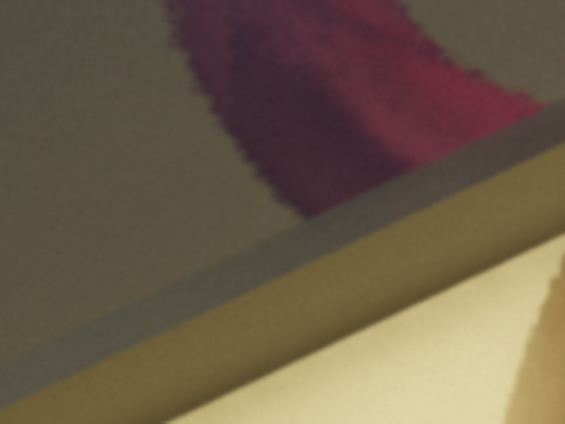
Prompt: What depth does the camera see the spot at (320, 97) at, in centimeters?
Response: Estimated at 51.1 cm.

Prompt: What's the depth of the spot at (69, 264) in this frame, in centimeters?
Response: Its depth is about 51.2 cm.

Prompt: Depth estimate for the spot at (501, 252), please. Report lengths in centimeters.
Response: That's 57.2 cm.

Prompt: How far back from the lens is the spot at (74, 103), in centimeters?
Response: I'd estimate 49.5 cm.

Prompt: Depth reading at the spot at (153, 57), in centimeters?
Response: I'd estimate 49.6 cm.

